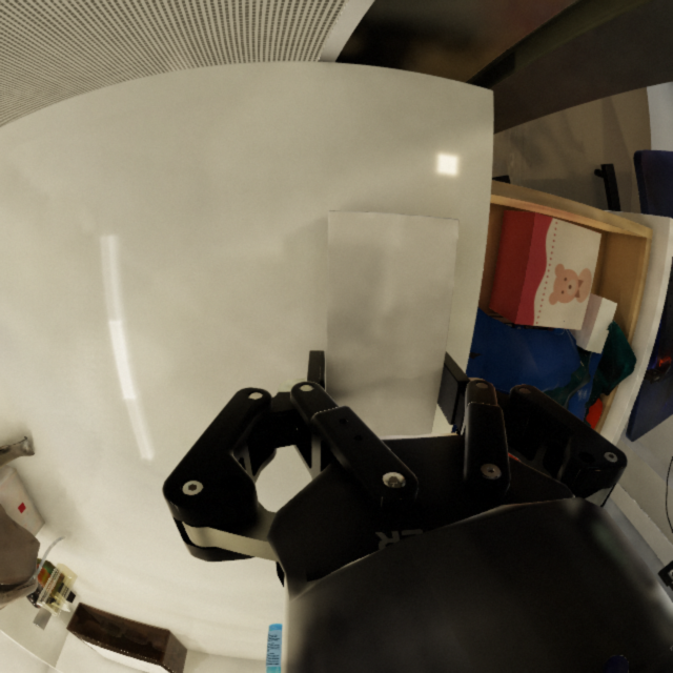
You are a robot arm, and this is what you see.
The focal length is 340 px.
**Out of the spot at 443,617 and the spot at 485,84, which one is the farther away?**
Ranking the spot at 443,617 and the spot at 485,84 by depth, the farther comes out as the spot at 485,84.

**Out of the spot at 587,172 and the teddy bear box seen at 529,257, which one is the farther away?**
Ranking the spot at 587,172 and the teddy bear box seen at 529,257 by depth, the farther comes out as the spot at 587,172.

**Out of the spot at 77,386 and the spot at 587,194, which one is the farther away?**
Ranking the spot at 77,386 and the spot at 587,194 by depth, the farther comes out as the spot at 587,194.

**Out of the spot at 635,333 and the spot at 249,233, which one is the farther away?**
Ranking the spot at 635,333 and the spot at 249,233 by depth, the farther comes out as the spot at 635,333.

